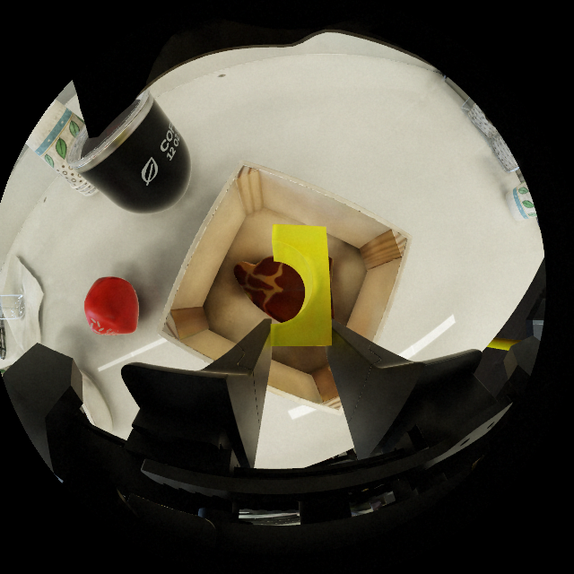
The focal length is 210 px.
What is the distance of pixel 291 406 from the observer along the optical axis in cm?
17.4

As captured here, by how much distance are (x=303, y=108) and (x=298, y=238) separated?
0.232 metres

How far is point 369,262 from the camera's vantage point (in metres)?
0.171

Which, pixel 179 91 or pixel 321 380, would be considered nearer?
pixel 321 380

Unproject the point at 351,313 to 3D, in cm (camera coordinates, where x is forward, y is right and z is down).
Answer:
(17.7, 5.7, 2.4)

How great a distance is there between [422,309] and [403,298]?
3.0cm

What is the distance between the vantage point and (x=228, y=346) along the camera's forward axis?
15.4 centimetres

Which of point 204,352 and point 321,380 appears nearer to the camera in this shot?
point 204,352

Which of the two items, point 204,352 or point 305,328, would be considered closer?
point 305,328

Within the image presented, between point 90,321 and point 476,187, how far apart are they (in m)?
0.527

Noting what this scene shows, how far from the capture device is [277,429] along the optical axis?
17.1 centimetres

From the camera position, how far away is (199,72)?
0.633ft

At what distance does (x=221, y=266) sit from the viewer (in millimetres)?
176

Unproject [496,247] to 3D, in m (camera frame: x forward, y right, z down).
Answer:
(0.196, 0.325, -0.060)

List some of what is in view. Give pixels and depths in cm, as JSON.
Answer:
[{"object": "yellow arch block", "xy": [308, 327], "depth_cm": 9.3}, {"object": "black tumbler", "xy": [134, 173], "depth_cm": 10.2}]

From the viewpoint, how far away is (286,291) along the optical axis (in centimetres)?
16.4

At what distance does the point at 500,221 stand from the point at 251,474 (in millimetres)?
438

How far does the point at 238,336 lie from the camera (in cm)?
17.2
